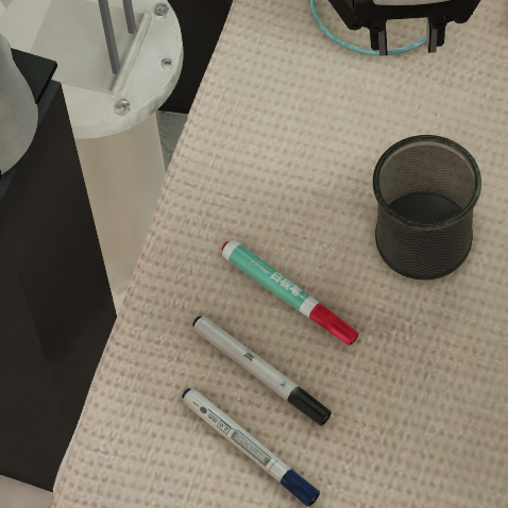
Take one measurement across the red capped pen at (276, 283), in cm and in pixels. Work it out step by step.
Actual size ≈ 9.8 cm
Edges: (223, 244), (312, 309)
Size in the image = √((312 − 223)² + (309 − 244)²) = 110 px
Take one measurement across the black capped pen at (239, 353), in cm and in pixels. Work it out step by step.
Actual size ≈ 10.6 cm
Edges: (194, 319), (291, 392)
Size in the image = √((291 − 194)² + (392 − 319)²) = 121 px
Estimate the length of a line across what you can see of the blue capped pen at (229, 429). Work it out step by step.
Actual size ≈ 11.1 cm
Edges: (183, 391), (283, 474)
Size in the image = √((283 − 183)² + (474 − 391)²) = 130 px
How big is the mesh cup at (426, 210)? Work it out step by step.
Actual size ≈ 12.9 cm
Edges: (426, 135), (426, 280)
Size in the image = 280 − 135 = 145 px
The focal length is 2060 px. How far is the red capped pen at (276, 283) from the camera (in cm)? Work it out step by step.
Depth = focal length × actual size / size in the image = 2060 × 9.8 / 110 = 183.5 cm
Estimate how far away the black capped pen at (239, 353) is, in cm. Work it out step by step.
Depth = focal length × actual size / size in the image = 2060 × 10.6 / 121 = 180.5 cm
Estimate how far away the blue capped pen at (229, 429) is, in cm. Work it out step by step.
Depth = focal length × actual size / size in the image = 2060 × 11.1 / 130 = 175.9 cm
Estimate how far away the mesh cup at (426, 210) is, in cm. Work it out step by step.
Depth = focal length × actual size / size in the image = 2060 × 12.9 / 145 = 183.3 cm
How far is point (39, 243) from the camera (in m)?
1.95
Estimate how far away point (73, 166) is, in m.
1.99
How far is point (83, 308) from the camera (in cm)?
215.5
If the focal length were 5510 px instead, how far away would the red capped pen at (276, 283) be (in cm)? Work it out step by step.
Depth = focal length × actual size / size in the image = 5510 × 9.8 / 110 = 490.9 cm
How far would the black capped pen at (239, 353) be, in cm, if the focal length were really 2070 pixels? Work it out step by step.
Depth = focal length × actual size / size in the image = 2070 × 10.6 / 121 = 181.3 cm
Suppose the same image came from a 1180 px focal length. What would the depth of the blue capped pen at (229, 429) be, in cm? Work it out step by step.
Depth = focal length × actual size / size in the image = 1180 × 11.1 / 130 = 100.8 cm
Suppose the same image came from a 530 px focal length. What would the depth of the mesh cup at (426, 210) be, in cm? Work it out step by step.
Depth = focal length × actual size / size in the image = 530 × 12.9 / 145 = 47.2 cm
